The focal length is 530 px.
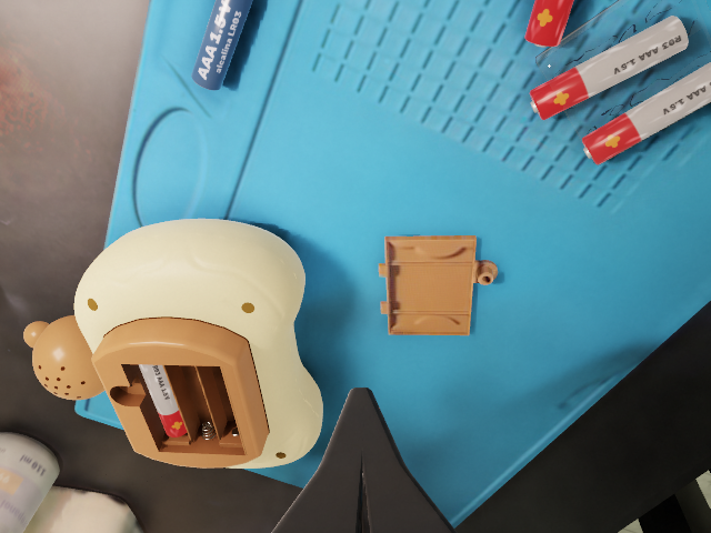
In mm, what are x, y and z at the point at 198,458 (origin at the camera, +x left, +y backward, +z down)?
(65, -217, 79)

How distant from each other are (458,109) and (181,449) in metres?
0.17

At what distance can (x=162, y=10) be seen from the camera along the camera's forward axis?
0.16 metres

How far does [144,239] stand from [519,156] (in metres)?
0.14

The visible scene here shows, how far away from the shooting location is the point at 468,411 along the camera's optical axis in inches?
10.19

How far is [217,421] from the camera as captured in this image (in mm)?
213

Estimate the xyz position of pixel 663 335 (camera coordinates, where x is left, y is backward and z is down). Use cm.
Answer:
(-12.9, -22.0, 2.9)

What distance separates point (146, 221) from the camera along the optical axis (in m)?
0.21

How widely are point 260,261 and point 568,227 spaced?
114 millimetres

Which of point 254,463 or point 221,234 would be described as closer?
point 221,234

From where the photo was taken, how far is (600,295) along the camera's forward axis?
213mm

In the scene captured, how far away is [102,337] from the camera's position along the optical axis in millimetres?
198

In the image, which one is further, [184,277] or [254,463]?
[254,463]

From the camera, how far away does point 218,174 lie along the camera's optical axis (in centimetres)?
19.5

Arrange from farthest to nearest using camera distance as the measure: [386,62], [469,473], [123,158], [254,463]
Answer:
[469,473] > [254,463] > [123,158] > [386,62]

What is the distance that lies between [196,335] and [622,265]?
16.2cm

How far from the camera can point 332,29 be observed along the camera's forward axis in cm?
16.4
